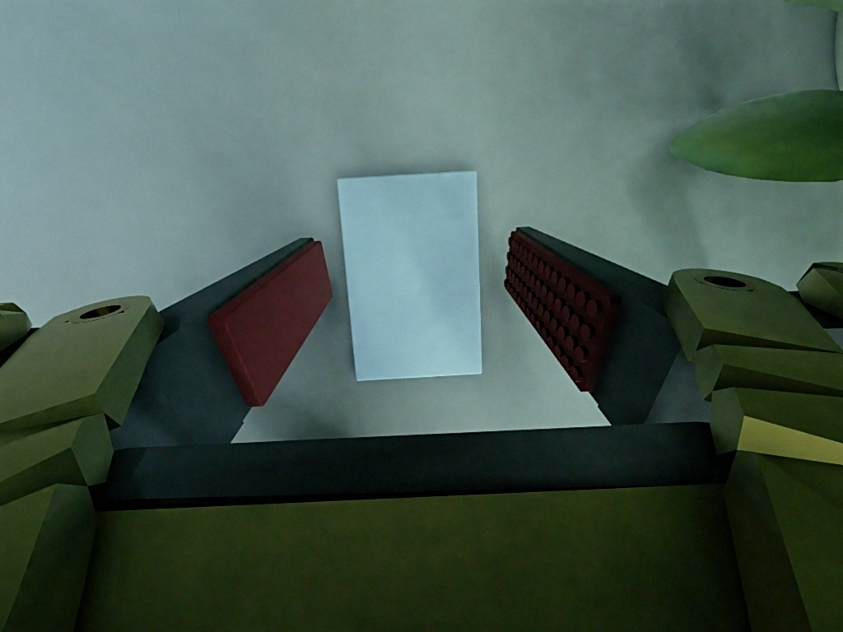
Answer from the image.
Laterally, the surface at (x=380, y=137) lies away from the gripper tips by 1.4 centimeters left.
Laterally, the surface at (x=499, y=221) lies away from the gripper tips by 3.5 centimeters right.
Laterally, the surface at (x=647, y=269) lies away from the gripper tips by 9.9 centimeters right.
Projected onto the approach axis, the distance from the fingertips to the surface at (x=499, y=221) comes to 1.8 centimeters.
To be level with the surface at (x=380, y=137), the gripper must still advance 3.0 centimeters.
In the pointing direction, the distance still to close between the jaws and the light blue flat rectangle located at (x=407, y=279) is 0.7 centimeters.
